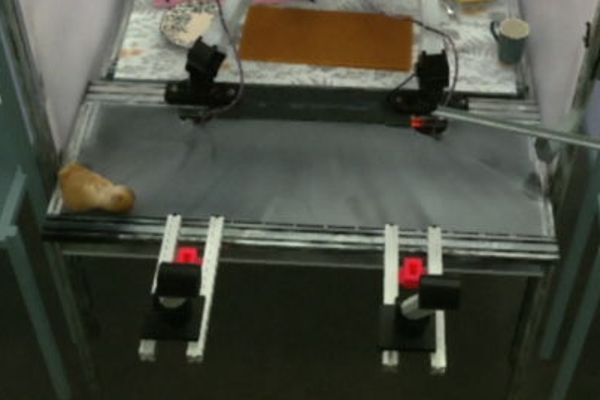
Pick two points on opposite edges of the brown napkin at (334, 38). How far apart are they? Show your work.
True size ≈ 48.7 cm
Endpoints: (242, 31), (411, 44)
Size in the image = √((411 - 242)² + (44 - 31)²) = 169 px
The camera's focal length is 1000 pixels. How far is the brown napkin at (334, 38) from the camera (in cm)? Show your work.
Depth = focal length × true size / size in the image = 1000 × 48.7 / 169 = 288.2 cm
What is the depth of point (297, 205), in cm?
242.9
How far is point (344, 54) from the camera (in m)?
2.816
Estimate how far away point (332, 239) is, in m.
2.361
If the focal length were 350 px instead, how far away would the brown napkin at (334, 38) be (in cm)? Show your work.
Depth = focal length × true size / size in the image = 350 × 48.7 / 169 = 100.9 cm
